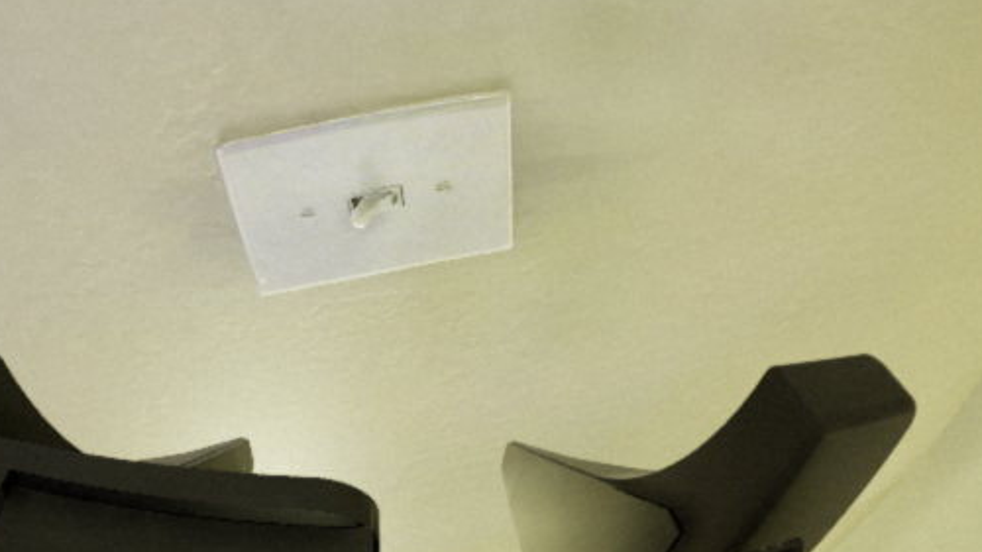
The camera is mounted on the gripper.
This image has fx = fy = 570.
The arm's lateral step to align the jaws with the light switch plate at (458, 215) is 1.4 in right.
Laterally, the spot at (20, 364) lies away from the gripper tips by 8.3 in left.
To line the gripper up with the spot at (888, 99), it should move 12.9 in right and 3.0 in up.
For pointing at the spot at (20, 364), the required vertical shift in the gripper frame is down.
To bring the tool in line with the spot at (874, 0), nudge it right.
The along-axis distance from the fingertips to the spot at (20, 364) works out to 4.0 in.
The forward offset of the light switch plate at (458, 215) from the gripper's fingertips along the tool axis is 4.9 in.
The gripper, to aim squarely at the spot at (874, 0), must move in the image up.
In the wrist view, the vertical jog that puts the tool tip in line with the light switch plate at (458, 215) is 0.5 in up.
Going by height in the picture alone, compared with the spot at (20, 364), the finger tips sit lower.
